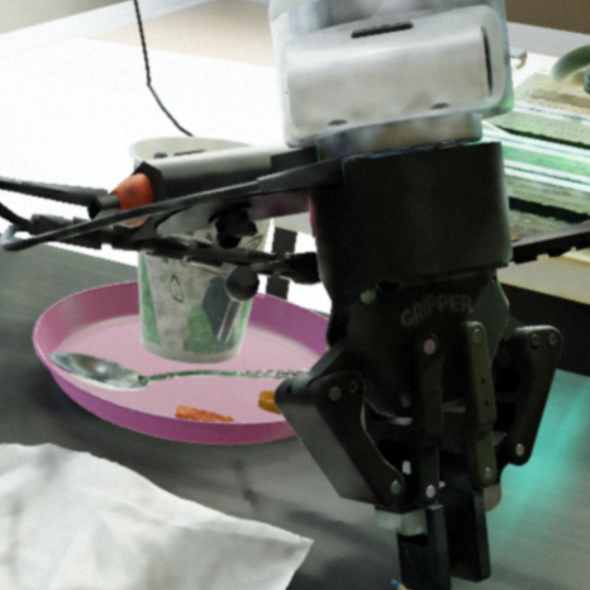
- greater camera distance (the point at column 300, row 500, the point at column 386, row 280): the point at column 300, row 500
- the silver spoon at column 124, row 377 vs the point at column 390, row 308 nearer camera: the point at column 390, row 308
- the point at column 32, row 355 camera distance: 27 inches
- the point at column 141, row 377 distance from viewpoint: 26 inches
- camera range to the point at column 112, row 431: 24 inches
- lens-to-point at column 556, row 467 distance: 25 inches
